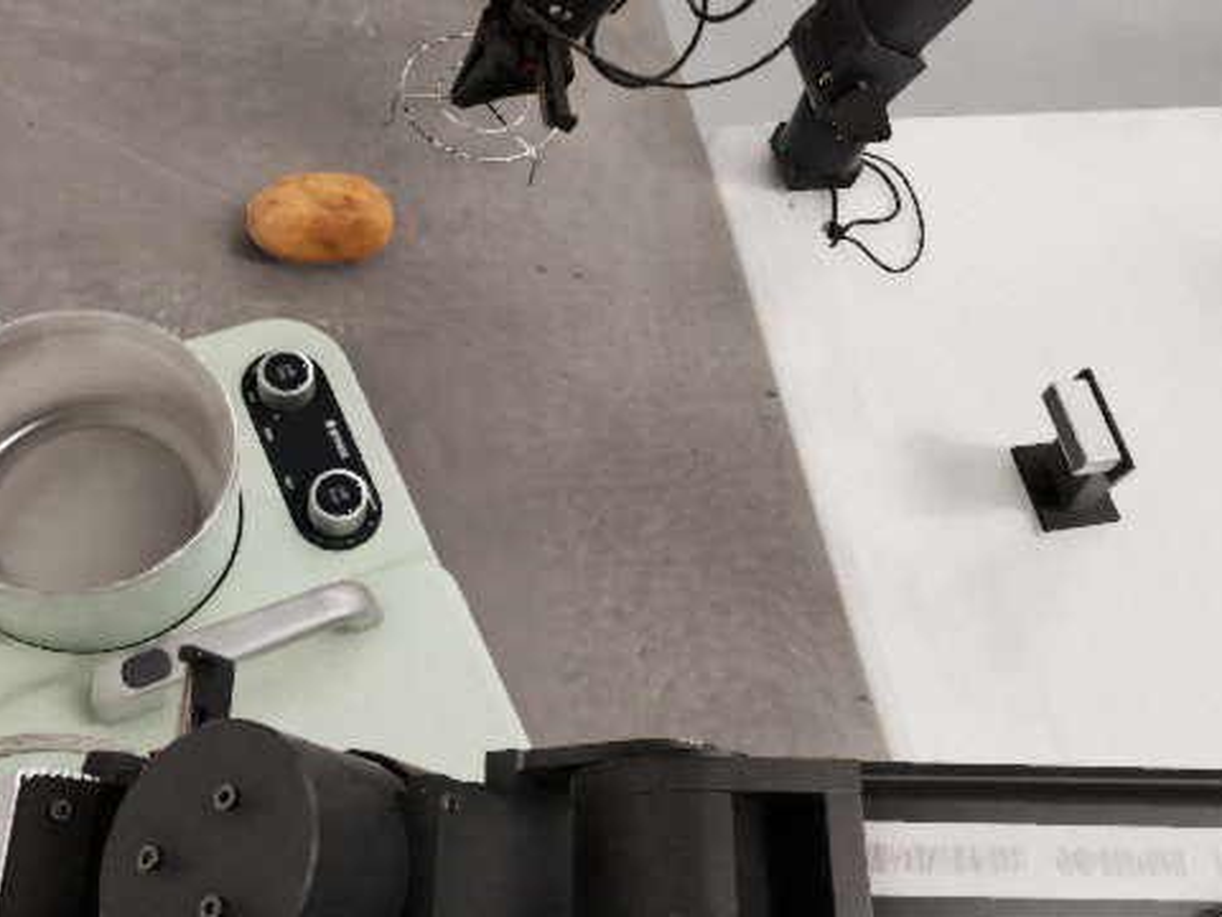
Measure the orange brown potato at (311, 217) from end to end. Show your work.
Actual size ≈ 9.5 cm
Endpoints: (246, 217), (392, 217)
Size in pixels = 392 − 246 = 146 px
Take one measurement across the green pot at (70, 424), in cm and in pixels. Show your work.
Actual size ≈ 17.5 cm
Endpoints: (63, 311), (72, 651)
Size in pixels = √((72 − 63)² + (651 − 311)²) = 340 px
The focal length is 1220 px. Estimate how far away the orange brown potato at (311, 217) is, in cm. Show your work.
Depth = focal length × actual size / size in pixels = 1220 × 9.5 / 146 = 79.4 cm
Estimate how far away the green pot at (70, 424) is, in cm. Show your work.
Depth = focal length × actual size / size in pixels = 1220 × 17.5 / 340 = 62.8 cm
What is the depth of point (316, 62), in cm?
92.2
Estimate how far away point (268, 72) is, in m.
0.909
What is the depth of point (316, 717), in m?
0.614
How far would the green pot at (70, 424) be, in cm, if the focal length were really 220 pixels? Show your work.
Depth = focal length × actual size / size in pixels = 220 × 17.5 / 340 = 11.3 cm
